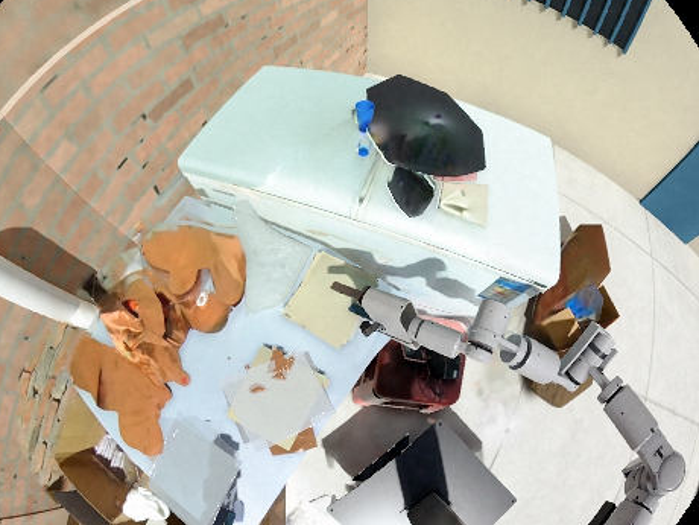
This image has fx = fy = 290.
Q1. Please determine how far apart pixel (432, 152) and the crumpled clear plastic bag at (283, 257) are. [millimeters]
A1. approximately 471 millimeters

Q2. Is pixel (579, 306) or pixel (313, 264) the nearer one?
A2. pixel (313, 264)

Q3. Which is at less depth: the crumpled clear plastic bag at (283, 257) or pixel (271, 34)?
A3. the crumpled clear plastic bag at (283, 257)

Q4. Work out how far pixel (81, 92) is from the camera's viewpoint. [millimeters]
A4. approximately 473 millimeters

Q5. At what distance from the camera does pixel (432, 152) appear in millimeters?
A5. approximately 711 millimeters

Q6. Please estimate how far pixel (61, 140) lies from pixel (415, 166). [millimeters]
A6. approximately 992 millimeters

